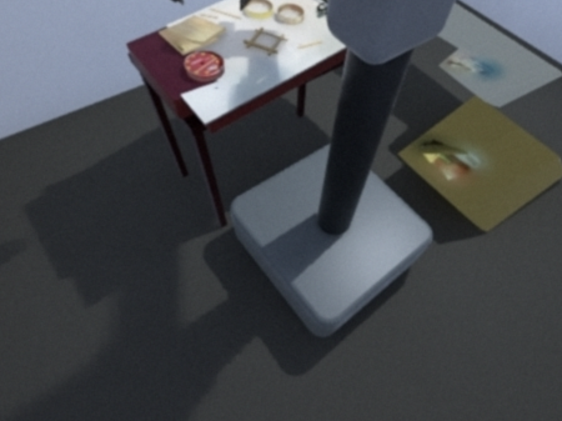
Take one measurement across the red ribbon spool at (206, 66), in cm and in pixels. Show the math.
Physical span ≈ 10.6 cm
Edges: (184, 66), (224, 66)
Span in the image = 224 − 184 = 40 px
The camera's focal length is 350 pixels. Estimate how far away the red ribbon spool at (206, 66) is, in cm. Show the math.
Depth = focal length × physical span / span in the image = 350 × 10.6 / 40 = 92.8 cm
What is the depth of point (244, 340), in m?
1.294
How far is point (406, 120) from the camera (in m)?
1.986
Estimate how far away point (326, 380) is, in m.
1.254
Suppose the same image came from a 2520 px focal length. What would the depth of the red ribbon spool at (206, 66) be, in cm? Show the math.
Depth = focal length × physical span / span in the image = 2520 × 10.6 / 40 = 667.8 cm
